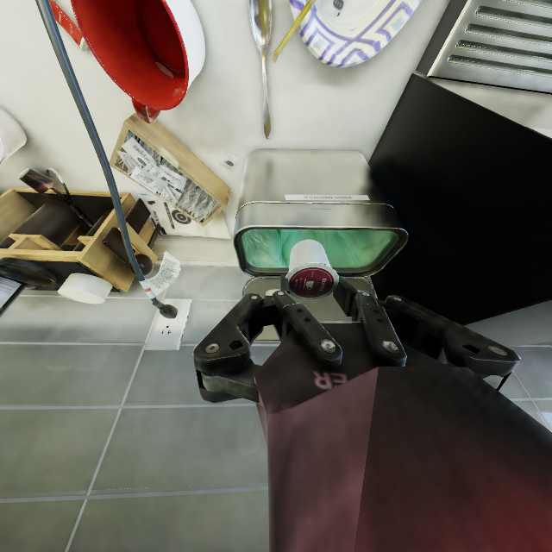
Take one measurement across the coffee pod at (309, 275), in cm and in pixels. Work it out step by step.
Physical size ≈ 6.1 cm
Opposite edges: (294, 245), (321, 298)
Size in pixels = √((321 − 294)² + (298 − 245)²) = 59 px
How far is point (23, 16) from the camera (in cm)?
20.8
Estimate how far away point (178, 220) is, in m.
0.46
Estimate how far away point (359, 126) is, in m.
0.30
